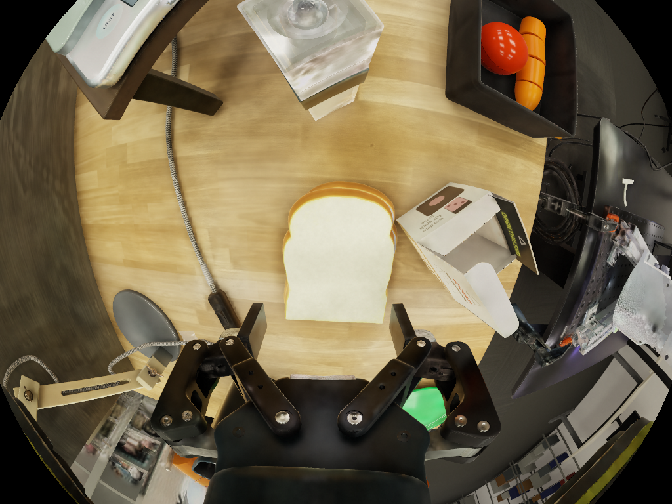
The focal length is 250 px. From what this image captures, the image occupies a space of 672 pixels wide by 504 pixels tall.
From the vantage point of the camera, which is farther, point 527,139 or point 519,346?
point 519,346

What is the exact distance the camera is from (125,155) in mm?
218

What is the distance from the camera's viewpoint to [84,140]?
0.661 feet

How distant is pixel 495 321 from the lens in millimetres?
130

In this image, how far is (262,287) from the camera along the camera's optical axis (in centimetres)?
28.4

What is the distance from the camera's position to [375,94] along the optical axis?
206mm

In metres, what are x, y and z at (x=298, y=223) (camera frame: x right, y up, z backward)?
(-0.032, 0.025, -0.212)

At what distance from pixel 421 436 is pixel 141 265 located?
37.0 centimetres

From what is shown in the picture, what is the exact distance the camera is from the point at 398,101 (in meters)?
0.208

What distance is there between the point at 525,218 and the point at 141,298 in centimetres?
54.3

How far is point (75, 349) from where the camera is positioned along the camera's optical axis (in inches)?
8.76

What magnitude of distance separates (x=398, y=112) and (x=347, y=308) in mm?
202

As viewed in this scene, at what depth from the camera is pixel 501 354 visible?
1.322 m

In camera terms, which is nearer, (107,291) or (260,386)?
(260,386)

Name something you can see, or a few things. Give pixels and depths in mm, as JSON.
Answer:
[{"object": "open white carton", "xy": [486, 228], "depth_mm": 219}, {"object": "small brown stool", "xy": [154, 92], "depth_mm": 110}, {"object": "desk lamp", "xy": [156, 367], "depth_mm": 285}]

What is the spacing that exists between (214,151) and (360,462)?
275 millimetres

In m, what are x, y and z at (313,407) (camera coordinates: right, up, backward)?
(-0.009, -0.062, -0.085)

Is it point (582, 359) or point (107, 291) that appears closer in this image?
point (107, 291)
